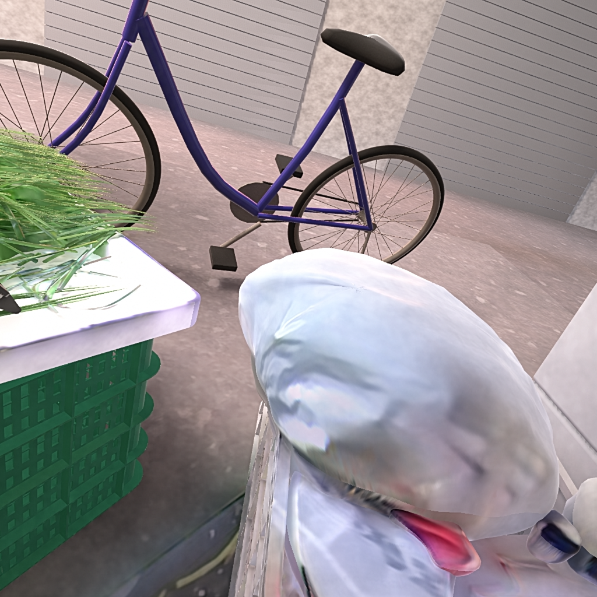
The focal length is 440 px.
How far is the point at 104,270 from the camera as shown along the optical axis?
59.1cm

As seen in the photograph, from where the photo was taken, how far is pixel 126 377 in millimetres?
611

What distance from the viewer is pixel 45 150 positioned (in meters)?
0.744

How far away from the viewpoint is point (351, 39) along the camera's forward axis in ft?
3.879

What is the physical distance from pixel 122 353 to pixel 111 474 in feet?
0.707

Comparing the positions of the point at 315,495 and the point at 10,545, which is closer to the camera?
the point at 315,495

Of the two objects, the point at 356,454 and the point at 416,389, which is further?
the point at 356,454

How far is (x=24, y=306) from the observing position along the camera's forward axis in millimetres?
472

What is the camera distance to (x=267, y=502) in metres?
0.514

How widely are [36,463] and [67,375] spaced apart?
0.420 feet

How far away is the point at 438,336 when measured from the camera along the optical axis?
42.1 centimetres

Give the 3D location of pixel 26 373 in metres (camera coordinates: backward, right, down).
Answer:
(-0.412, -0.254, 0.070)

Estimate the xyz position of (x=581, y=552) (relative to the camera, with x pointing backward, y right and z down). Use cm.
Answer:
(-48.1, 30.8, 27.6)

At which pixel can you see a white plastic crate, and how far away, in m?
(263,491), 0.590 m

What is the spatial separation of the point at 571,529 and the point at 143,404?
578mm

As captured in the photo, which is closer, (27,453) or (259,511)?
(259,511)

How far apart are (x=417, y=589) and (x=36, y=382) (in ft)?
1.460

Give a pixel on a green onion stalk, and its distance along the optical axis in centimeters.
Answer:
(32, 308), 47.6 centimeters

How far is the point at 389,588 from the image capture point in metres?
0.416
